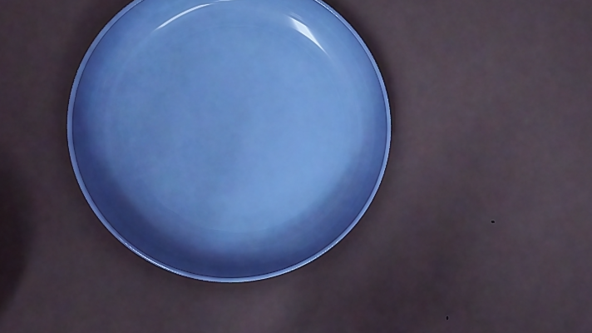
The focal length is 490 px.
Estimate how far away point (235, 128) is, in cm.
32.9
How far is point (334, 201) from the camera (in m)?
0.34
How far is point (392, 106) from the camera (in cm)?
36.3
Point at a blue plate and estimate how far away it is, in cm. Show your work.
Pixel: (225, 126)
Opposite edges: (67, 126), (390, 126)
Span in pixels = 390 - 67 = 323 px
Actual span: about 20.1 cm
Depth = focal length * actual span / span in pixels = 490 * 20.1 / 323 = 30.5 cm
